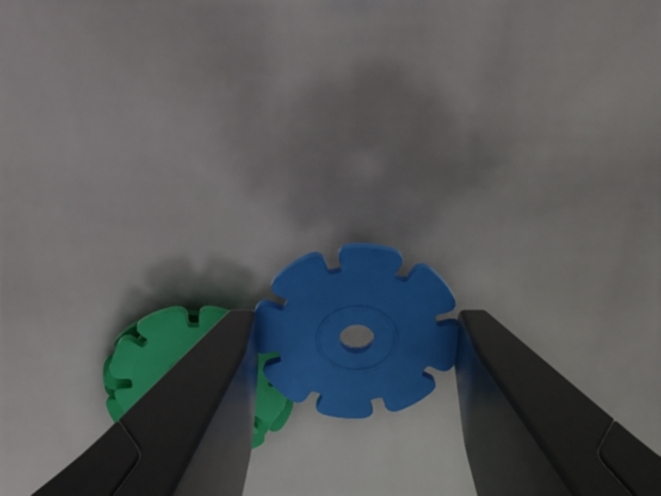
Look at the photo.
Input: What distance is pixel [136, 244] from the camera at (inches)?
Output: 5 inches
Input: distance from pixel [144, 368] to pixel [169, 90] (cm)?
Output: 5 centimeters
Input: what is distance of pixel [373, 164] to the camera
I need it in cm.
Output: 13 centimeters
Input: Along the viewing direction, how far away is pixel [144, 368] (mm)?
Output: 142 millimeters
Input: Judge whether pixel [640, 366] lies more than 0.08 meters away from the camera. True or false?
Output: true
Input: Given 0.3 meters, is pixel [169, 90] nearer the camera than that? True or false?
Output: true
